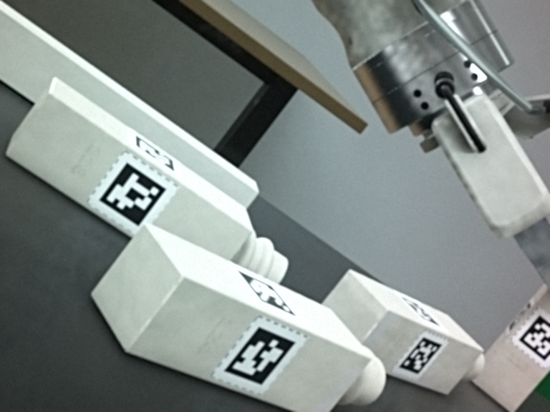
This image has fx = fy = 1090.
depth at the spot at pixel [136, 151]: 0.435 m.
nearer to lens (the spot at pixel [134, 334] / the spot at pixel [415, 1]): The spot at pixel [134, 334].
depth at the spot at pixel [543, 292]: 0.651 m.
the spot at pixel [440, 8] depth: 0.627 m.
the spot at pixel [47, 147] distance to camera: 0.429 m.
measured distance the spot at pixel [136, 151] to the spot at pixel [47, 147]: 0.035 m.
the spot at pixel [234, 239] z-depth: 0.452 m.
